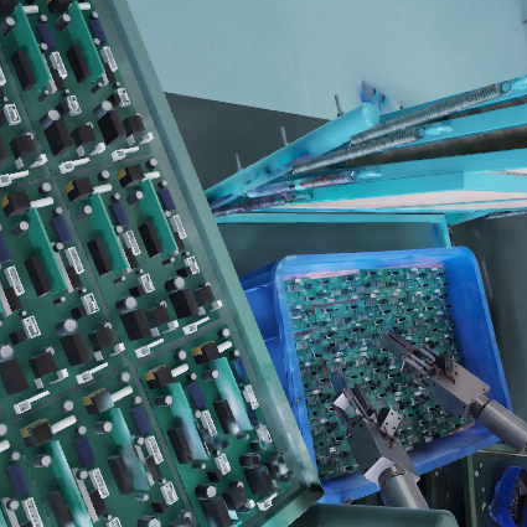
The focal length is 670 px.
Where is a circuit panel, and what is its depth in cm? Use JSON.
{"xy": [438, 323], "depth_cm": 154.0}
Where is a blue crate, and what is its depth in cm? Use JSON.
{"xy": [501, 504], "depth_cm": 168.2}
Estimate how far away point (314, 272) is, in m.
1.32
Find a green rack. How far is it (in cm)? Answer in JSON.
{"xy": [272, 399], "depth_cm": 72.7}
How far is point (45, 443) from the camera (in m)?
0.57
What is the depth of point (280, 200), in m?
1.01
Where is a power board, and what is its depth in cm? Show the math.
Position in the image: (218, 454)
Edges: (177, 347), (253, 515)
Apparent size = sqrt((253 - 177)^2 + (515 - 347)^2) = 184 px
True size: about 18.4 cm
Depth = focal length * true size / apparent size = 670 * 18.4 / 184 = 67.0 cm
